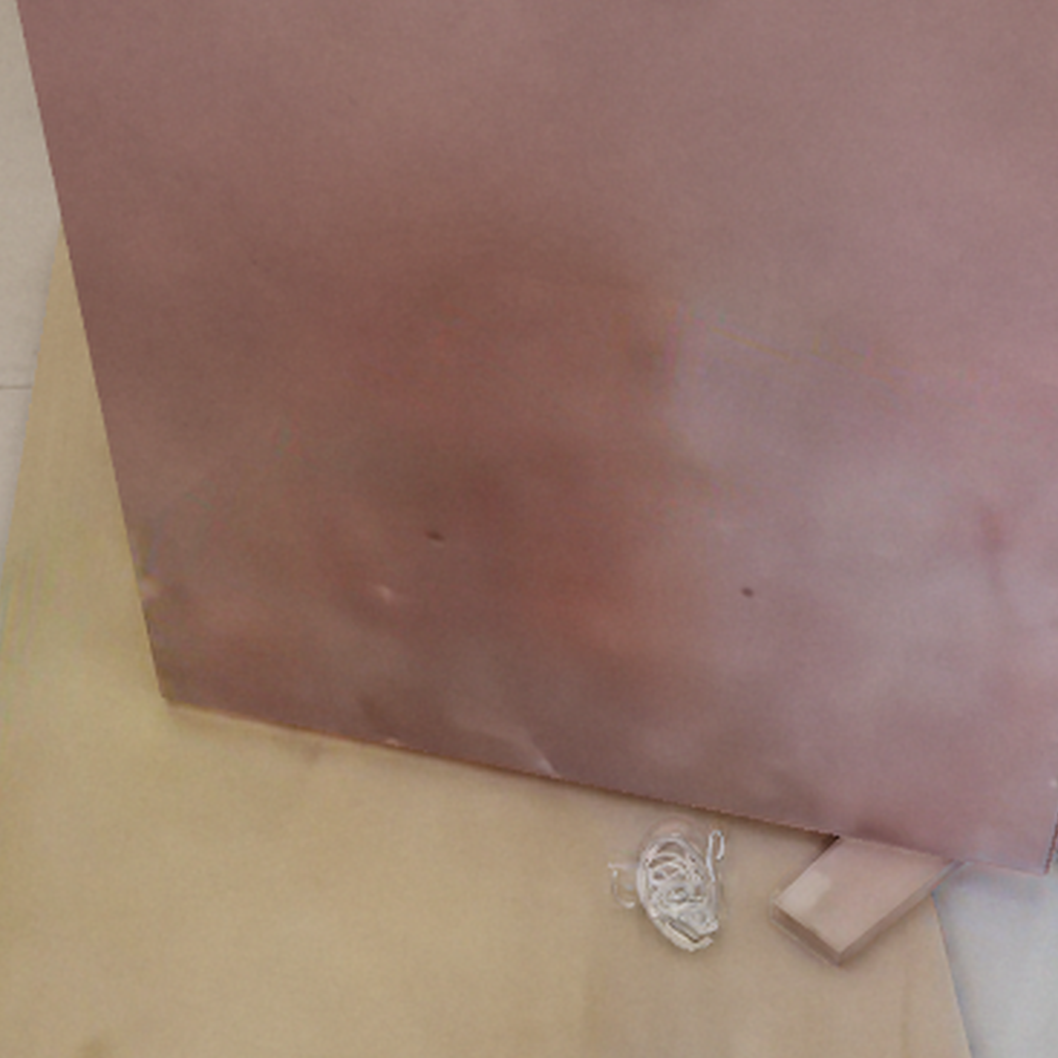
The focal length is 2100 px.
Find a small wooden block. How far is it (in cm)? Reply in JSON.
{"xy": [843, 877], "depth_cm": 132.4}
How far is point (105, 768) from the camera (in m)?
1.371
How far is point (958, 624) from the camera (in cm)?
119.3
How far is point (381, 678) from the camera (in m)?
1.332
